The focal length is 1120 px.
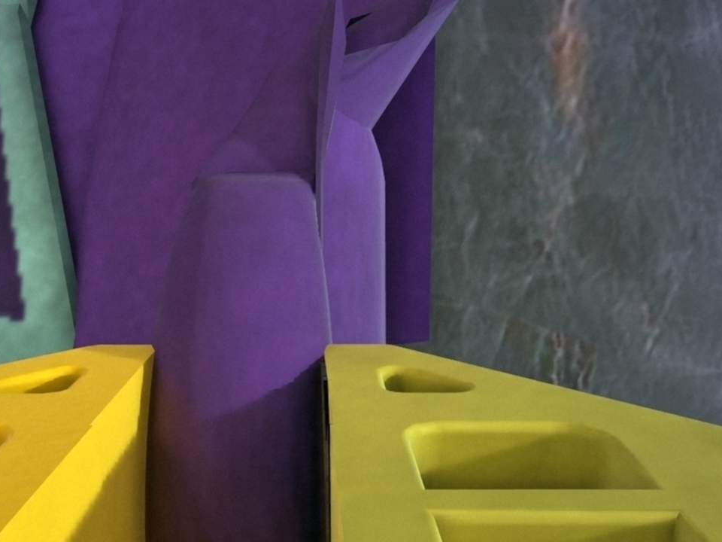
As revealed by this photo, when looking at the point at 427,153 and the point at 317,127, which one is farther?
the point at 427,153

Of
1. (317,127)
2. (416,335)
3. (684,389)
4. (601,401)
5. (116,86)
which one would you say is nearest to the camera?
(601,401)

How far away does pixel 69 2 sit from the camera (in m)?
0.226

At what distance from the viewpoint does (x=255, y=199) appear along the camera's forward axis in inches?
3.29

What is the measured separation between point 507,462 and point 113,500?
0.024m

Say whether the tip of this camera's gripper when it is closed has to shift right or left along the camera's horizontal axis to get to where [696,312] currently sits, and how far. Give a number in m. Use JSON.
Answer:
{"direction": "right", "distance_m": 0.068}

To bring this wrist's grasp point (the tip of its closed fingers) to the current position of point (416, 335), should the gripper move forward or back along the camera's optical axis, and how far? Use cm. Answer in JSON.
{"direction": "forward", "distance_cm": 7.9}

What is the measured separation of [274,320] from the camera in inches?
2.97

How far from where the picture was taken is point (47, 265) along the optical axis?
211 mm

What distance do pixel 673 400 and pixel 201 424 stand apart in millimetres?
142

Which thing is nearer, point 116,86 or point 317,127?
point 317,127

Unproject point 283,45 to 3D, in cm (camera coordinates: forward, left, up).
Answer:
(19.5, 1.4, 3.9)

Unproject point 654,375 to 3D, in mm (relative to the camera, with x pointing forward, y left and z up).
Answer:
(199, -52, -18)

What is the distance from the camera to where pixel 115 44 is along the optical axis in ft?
0.729

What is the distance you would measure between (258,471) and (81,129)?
161mm

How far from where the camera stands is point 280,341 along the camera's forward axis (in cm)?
7.5

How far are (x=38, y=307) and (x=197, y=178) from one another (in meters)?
0.127

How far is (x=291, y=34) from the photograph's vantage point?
195mm

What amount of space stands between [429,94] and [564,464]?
119 mm

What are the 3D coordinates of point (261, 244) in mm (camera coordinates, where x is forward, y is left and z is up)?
(79, 7, 2)

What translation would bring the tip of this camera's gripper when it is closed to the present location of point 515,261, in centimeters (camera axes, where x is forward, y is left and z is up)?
(12.0, -3.7, 1.2)

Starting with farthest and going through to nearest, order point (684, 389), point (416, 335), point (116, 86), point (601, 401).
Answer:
point (116, 86)
point (684, 389)
point (416, 335)
point (601, 401)

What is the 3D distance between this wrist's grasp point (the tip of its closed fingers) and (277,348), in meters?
0.014

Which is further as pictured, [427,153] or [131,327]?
[131,327]

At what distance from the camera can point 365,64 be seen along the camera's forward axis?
115 mm

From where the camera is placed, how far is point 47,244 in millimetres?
212
